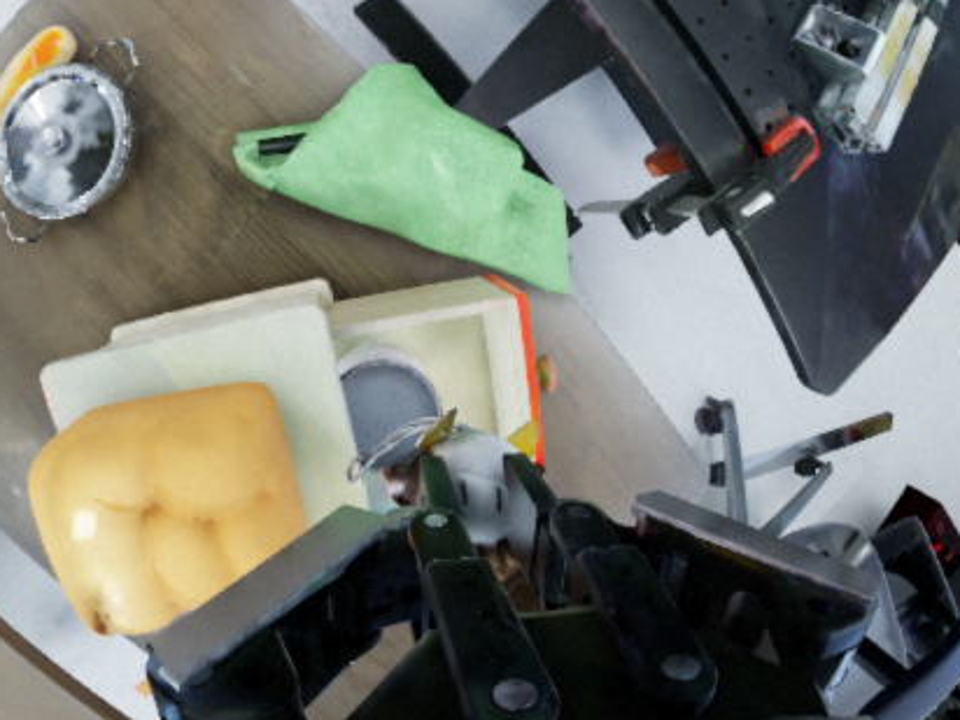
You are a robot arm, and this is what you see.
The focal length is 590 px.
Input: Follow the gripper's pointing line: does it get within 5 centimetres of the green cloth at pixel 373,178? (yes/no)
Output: No.
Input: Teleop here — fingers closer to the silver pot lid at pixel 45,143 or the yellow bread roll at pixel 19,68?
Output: The silver pot lid.
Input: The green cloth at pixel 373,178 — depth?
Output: 32.6 centimetres.
